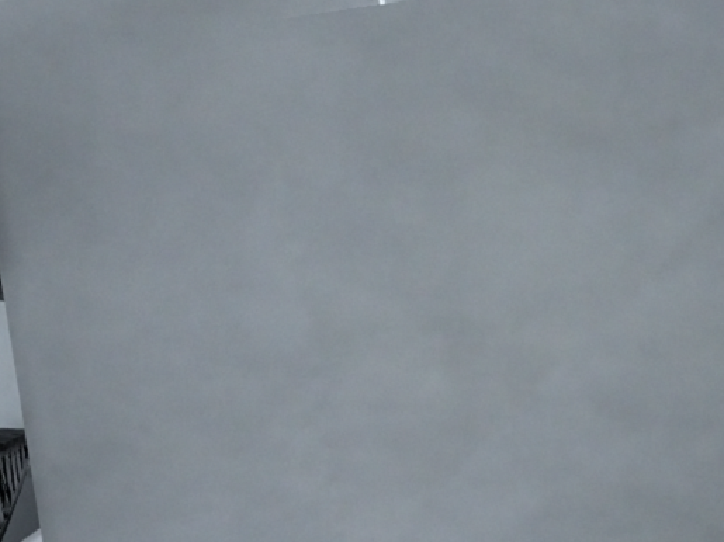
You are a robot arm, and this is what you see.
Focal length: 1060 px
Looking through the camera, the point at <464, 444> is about 146 mm away.
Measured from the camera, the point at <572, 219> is 136 mm away.
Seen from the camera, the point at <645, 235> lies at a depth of 134 mm.
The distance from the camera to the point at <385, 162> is 142 mm.
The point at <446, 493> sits 149 mm from the camera.
